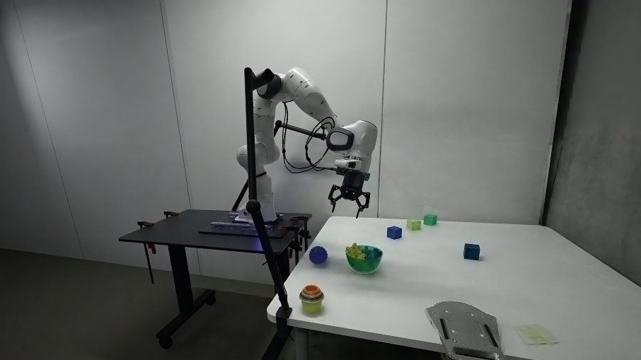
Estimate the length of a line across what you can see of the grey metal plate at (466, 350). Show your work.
True span ≈ 16.5 cm
Opposite edges: (440, 355), (498, 333)
Span in pixels = √((498 − 440)² + (355 − 333)²) = 62 px
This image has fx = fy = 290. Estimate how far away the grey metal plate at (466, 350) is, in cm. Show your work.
Depth = focal length × true span / span in pixels = 290 × 16.5 / 62 = 77.2 cm
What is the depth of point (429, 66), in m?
1.62
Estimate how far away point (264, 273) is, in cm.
241.2
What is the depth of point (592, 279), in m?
1.09
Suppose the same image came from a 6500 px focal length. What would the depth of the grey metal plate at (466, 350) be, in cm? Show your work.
Depth = focal length × true span / span in pixels = 6500 × 16.5 / 62 = 1729.8 cm
